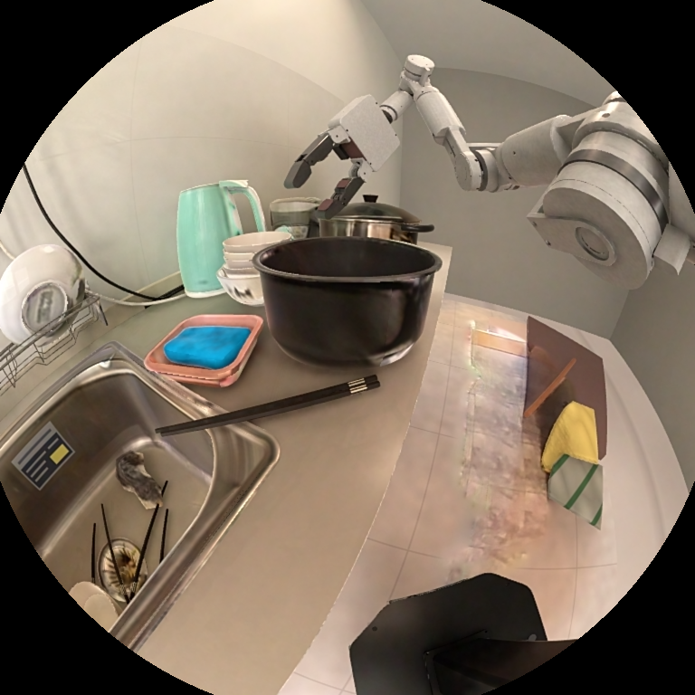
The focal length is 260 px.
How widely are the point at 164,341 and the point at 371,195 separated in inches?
22.66

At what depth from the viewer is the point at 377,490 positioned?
17.5 cm

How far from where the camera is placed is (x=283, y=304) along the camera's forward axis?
0.25m

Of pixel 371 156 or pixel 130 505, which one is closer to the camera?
pixel 130 505

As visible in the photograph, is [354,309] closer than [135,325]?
Yes

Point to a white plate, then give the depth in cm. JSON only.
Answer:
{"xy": [64, 287], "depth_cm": 21.1}

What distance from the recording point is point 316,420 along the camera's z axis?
0.23 m

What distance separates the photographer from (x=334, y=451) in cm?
20.6

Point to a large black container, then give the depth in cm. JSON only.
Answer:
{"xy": [363, 284], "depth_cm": 21.9}

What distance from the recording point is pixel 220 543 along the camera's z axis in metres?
0.13

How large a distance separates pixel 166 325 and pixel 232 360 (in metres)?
0.23

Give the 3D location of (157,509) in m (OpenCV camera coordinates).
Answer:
(-0.316, 0.269, 0.284)

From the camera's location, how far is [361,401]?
25.5cm

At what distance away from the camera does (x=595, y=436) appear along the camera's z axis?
77.2cm

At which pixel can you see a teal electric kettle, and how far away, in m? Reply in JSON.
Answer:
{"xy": [196, 234], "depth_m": 0.413}

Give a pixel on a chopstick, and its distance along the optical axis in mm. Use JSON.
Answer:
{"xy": [252, 416], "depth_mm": 222}

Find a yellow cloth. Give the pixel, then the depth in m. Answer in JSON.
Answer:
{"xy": [569, 441], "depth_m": 0.804}

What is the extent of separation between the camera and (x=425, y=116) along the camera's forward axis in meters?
0.37

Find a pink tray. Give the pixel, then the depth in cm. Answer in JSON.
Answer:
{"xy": [161, 362], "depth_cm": 27.6}

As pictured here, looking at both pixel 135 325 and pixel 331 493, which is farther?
pixel 135 325

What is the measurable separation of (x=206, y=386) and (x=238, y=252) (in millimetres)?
220

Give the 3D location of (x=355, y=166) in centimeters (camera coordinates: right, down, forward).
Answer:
(1.7, -39.6, 46.3)

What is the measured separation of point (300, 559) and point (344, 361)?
191mm
